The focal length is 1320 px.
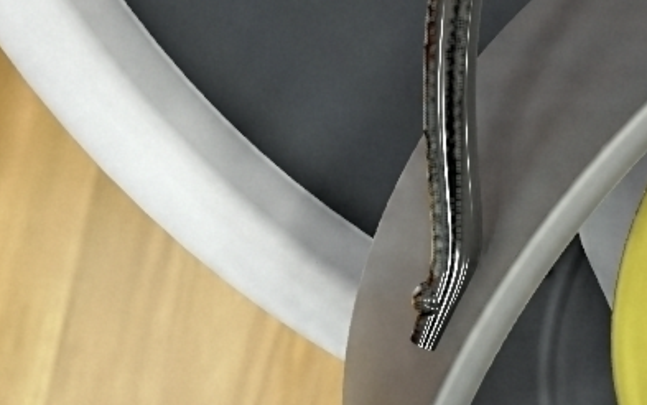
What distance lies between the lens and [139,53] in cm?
17.5

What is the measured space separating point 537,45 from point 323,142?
78 mm

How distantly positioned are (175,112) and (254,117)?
1.4cm

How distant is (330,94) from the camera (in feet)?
0.602

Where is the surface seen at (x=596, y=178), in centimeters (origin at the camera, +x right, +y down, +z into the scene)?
(1.6, -0.1, 7.9)

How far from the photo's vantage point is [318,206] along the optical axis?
187 mm

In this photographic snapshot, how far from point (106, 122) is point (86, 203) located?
0.219 metres

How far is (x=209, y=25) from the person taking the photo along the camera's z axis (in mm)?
179

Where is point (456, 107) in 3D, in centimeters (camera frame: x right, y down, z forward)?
(0.9, -0.6, 8.8)

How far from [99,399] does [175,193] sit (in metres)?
0.242

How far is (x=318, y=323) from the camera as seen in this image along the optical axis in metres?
0.179

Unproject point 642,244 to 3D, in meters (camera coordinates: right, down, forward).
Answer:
(0.022, 0.003, 0.092)

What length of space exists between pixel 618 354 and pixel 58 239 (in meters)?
0.308

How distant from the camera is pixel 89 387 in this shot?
0.400m

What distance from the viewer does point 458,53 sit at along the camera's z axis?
0.286 feet

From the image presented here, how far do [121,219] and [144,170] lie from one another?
0.218 metres

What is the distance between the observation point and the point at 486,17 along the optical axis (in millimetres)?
182

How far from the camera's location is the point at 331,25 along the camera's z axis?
0.593 ft

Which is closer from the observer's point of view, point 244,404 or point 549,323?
point 549,323
